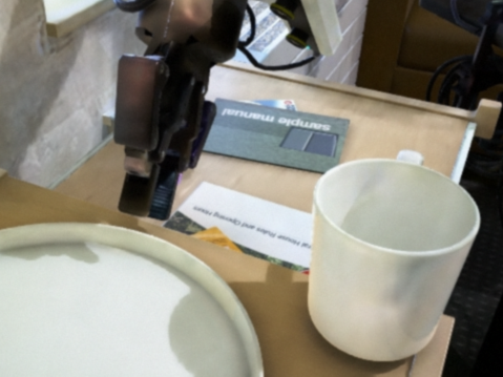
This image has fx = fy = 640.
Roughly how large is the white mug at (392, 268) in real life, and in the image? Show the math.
True size ~ 13.2 cm
Edge pixels: (388, 361), (399, 151)
Apparent size = sqrt((399 - 388)**2 + (361 - 151)**2) = 210 px
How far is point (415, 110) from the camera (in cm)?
73.1
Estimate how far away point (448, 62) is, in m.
0.881
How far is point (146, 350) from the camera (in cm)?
39.6
